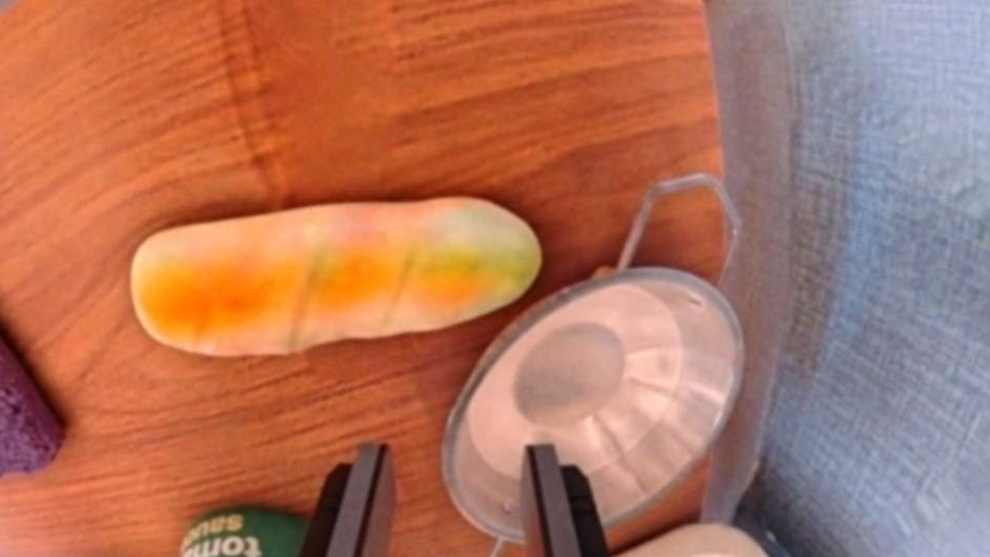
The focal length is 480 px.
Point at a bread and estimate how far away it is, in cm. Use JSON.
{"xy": [460, 242], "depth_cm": 10.2}
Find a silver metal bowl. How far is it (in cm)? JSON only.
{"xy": [647, 390], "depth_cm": 16.1}
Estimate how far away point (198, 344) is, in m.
0.097
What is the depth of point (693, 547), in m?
0.201
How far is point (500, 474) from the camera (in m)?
0.151
